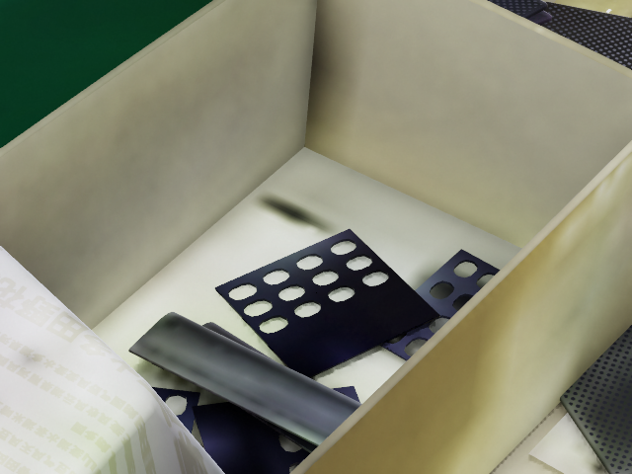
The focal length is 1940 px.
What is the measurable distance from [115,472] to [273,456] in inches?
3.91

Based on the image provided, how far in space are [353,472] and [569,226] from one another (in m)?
0.088

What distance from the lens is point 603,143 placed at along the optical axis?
1.733 feet

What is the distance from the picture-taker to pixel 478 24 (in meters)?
0.534

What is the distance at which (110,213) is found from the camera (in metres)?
0.524

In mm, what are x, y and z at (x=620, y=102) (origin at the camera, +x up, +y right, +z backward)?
(36, 81, -516)

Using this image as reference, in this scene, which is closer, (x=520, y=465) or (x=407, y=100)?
(x=520, y=465)

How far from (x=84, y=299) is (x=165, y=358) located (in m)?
0.035

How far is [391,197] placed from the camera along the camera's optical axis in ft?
1.920

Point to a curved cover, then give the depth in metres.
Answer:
(257, 386), 0.504 metres

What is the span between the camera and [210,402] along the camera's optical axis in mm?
521

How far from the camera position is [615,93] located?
0.515 meters

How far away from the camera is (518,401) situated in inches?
19.88

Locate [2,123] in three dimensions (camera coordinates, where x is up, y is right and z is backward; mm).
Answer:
(36, -99, -613)

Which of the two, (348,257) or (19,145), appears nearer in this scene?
(19,145)

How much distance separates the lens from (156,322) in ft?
1.780

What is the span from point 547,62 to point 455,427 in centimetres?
11.1

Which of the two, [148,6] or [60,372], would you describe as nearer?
[60,372]
